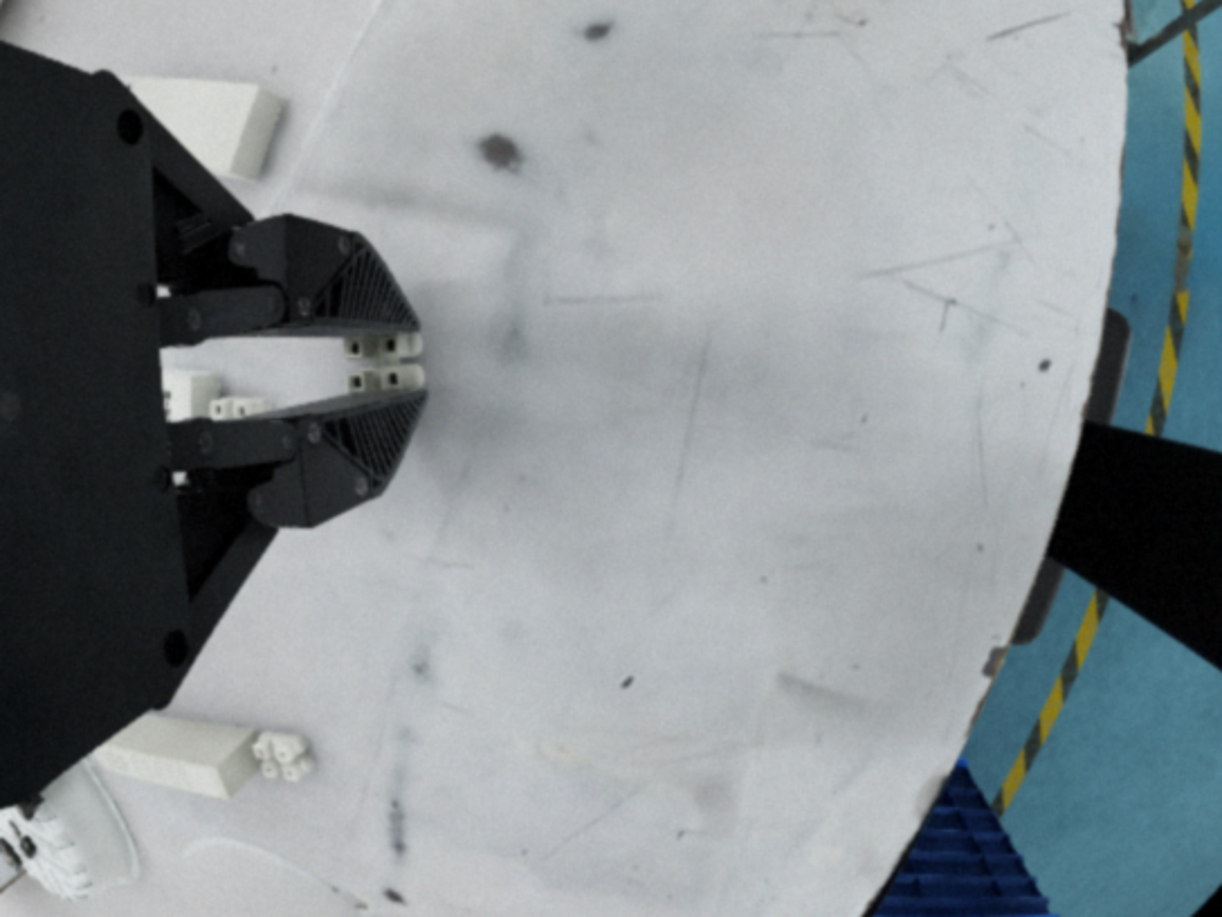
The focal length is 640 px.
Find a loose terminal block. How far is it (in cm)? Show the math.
Pixel: (362, 383)
Endpoints: (381, 334), (385, 391)
Size in the image = √((385 − 381)² + (391 − 334)²) = 57 px
Physical size ≈ 1.7 cm
Depth = focal length × physical size ÷ size in the image = 640 × 1.7 ÷ 57 = 19.1 cm
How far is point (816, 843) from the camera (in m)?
0.226
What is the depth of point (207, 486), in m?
0.102
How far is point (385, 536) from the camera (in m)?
0.222
